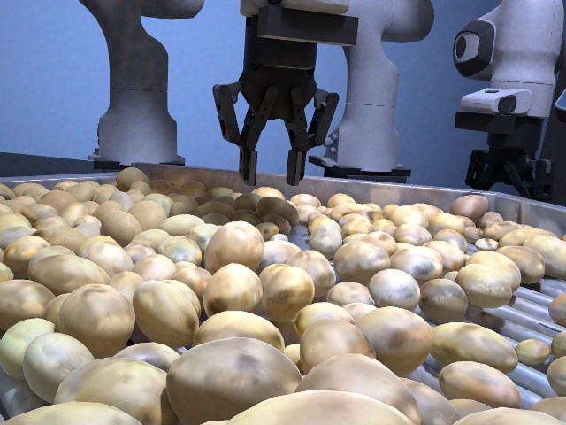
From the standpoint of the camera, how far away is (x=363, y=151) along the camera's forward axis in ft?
4.030

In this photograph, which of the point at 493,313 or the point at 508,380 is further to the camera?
the point at 493,313

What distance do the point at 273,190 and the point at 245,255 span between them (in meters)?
0.364

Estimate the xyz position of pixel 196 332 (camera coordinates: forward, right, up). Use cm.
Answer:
(33.3, -5.0, -7.0)

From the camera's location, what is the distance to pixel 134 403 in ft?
0.785

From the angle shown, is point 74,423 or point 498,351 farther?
point 498,351

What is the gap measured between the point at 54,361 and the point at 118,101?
2.821 ft

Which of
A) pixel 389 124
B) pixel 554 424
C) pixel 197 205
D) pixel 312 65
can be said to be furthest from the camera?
pixel 389 124

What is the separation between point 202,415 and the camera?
0.235m

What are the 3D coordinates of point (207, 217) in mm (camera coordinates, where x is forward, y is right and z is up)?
(618, -82, -5)

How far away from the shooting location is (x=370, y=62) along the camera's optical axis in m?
1.193

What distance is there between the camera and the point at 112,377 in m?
0.249

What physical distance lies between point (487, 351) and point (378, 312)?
0.072 m

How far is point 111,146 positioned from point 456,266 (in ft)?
2.471

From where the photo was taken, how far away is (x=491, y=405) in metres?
0.304

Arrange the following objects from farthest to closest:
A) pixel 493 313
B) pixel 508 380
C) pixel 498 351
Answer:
pixel 493 313 → pixel 498 351 → pixel 508 380

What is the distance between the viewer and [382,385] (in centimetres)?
18.9

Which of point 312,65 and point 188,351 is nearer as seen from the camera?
point 188,351

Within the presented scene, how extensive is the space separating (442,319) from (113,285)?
0.809 feet

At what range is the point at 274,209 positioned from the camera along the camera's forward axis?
26.85 inches

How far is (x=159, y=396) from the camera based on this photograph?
0.247 metres

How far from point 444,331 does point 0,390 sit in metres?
0.265

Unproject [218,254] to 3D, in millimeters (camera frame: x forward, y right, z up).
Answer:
(435, -49, -32)
